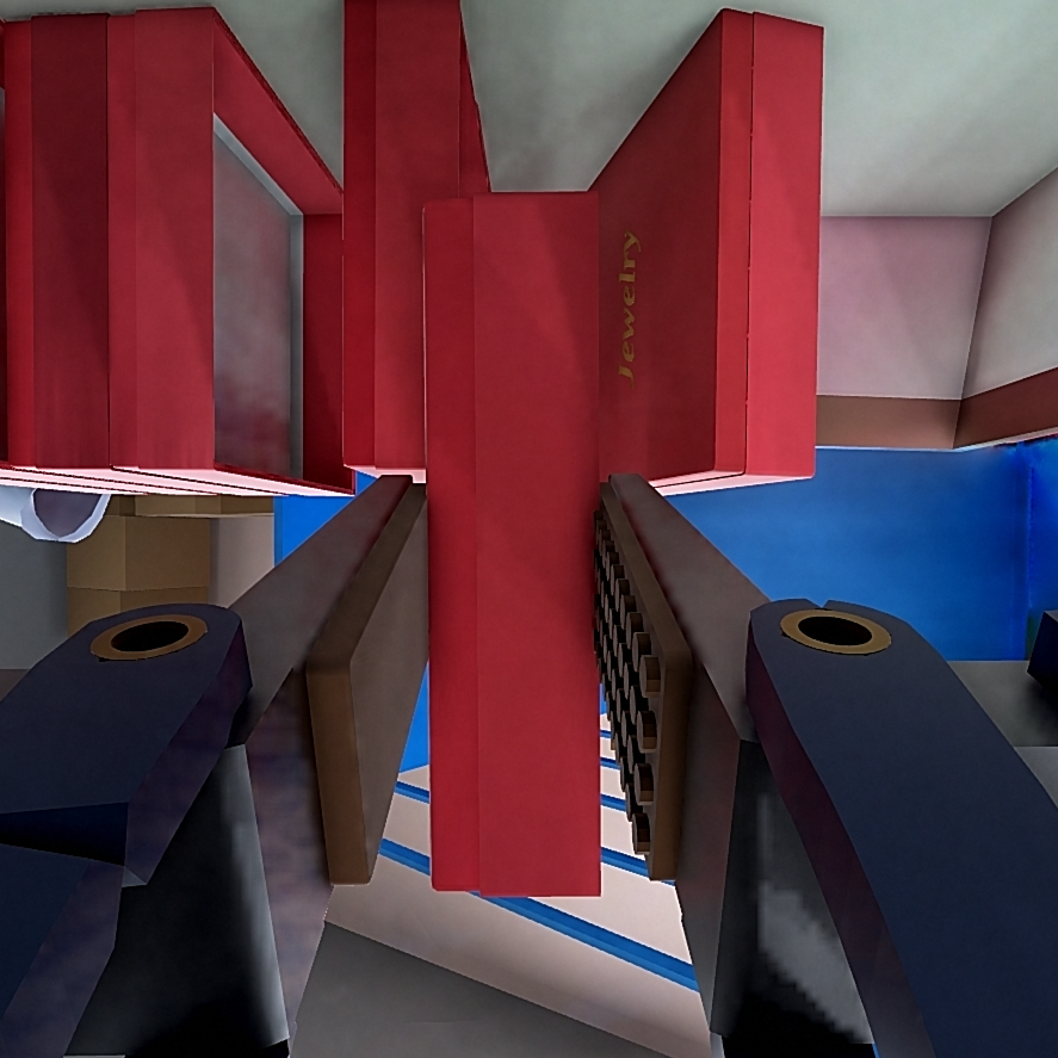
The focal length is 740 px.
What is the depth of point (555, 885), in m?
0.095
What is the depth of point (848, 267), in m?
0.232
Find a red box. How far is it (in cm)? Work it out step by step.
Position in the image: (539, 742)
Endpoints: (510, 192), (513, 896)
Size in the image = √((513 - 510)² + (896 - 192)²) = 704 px
True size ≈ 8.9 cm
Depth = focal length · true size / size in the image = 740 · 8.9 / 704 = 9.4 cm
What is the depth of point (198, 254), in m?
0.145
